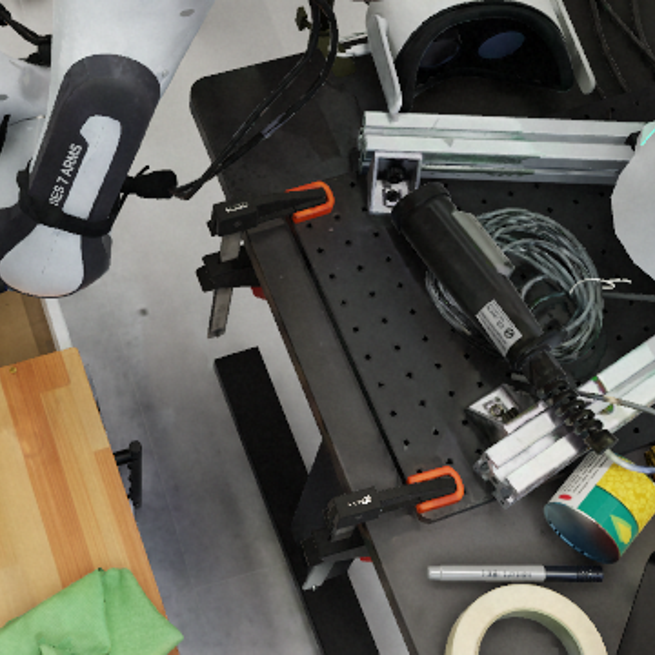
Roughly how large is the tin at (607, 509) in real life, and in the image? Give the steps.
Real size ~ 6.3 cm
Edges: (568, 478), (638, 534)
Apparent size = sqrt((638 - 568)**2 + (534 - 478)**2) = 90 px
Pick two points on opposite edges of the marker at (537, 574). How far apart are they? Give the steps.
Real size ~ 13.4 cm
Edges: (426, 574), (604, 574)
Apparent size = 604 - 426 = 178 px
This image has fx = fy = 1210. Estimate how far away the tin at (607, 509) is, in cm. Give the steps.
Distance from the camera = focal length * real size / apparent size = 1210 * 6.3 / 90 = 84.7 cm
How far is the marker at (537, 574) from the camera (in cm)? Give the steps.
Distance from the camera = focal length * real size / apparent size = 1210 * 13.4 / 178 = 91.1 cm
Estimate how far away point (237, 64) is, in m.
1.990
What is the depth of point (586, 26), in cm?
113.9
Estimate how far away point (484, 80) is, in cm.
110.3
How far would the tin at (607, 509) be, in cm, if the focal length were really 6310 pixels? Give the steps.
Distance from the camera = focal length * real size / apparent size = 6310 * 6.3 / 90 = 441.7 cm
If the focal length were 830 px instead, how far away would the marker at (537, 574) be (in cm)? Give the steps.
Distance from the camera = focal length * real size / apparent size = 830 * 13.4 / 178 = 62.5 cm
